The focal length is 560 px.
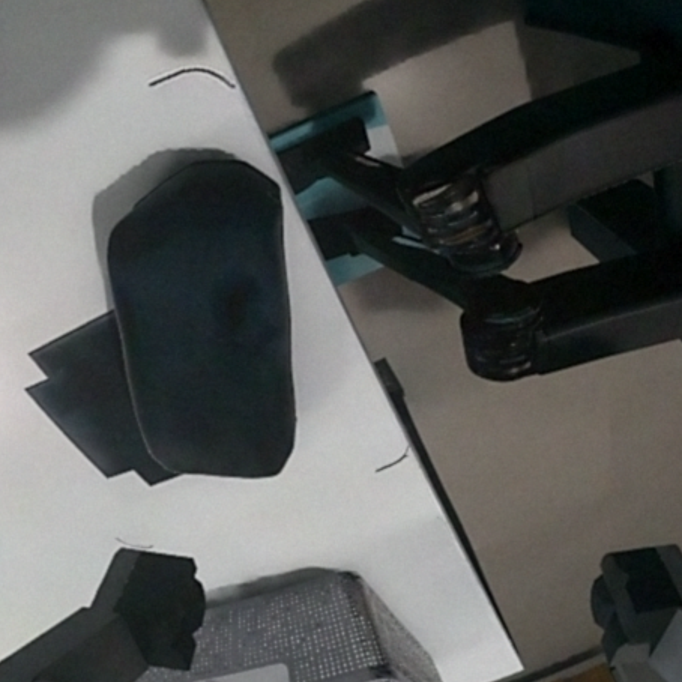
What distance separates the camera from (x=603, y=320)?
653mm

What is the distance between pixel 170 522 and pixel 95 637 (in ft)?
1.309

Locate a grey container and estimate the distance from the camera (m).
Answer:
(298,664), 0.454 m

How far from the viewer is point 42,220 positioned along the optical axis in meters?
0.290

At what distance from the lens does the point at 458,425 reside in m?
1.519

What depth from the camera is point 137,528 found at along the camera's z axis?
45.1 centimetres

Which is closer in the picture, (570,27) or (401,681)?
(401,681)

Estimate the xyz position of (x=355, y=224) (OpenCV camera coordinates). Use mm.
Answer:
(26, -218, 1044)

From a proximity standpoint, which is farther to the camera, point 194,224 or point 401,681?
point 401,681

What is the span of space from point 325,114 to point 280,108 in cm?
9.0

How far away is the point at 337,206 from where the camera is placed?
42.01 inches

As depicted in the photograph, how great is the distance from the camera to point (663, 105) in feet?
1.591

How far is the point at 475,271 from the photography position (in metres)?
0.619

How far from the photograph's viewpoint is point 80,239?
301 millimetres

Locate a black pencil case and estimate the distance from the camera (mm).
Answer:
(205, 310), 270 mm

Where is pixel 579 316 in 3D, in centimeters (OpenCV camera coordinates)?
(29.6, -2.8, 66.0)

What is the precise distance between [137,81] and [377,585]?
0.505m

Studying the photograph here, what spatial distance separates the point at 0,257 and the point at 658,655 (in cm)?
35.8

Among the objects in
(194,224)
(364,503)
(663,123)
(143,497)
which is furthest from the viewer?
(663,123)
